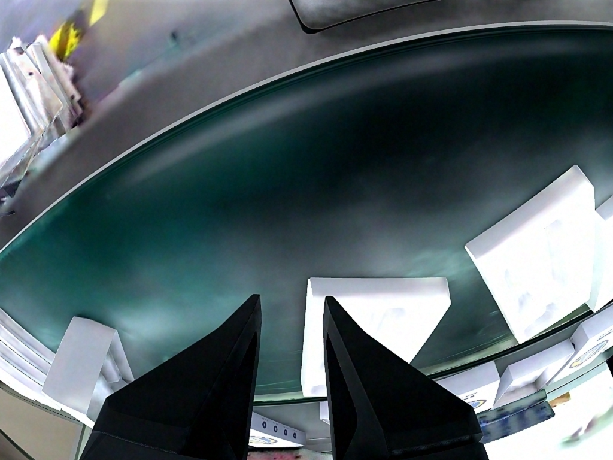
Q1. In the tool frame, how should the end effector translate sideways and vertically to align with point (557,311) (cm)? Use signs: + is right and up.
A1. 26.8, -9.4

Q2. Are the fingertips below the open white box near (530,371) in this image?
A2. no

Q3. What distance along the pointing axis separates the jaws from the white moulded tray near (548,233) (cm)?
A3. 4.9

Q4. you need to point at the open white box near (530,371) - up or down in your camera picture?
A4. down

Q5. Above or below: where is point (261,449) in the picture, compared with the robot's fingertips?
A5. below

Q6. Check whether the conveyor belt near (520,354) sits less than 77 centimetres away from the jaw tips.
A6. yes

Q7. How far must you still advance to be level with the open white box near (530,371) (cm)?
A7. 6.3

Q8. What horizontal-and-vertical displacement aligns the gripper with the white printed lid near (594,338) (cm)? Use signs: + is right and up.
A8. 37.7, -14.6

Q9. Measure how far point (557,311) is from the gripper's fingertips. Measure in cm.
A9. 29.0

